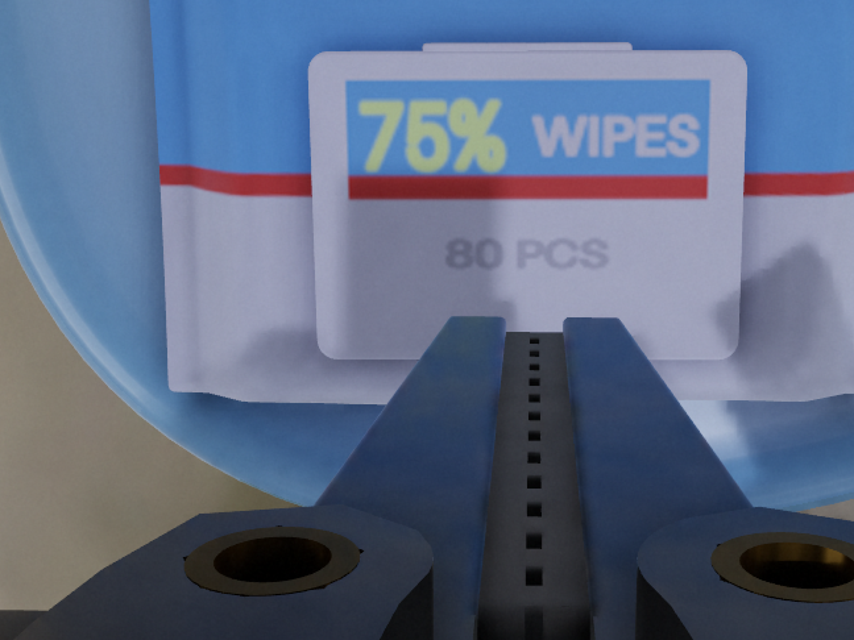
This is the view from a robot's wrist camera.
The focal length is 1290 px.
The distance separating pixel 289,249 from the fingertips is 162 millimetres.
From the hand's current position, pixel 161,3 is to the left.
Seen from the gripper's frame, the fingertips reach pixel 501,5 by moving 7 millimetres left, 40 millimetres up and 156 millimetres forward.
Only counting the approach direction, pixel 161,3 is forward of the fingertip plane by 185 millimetres.
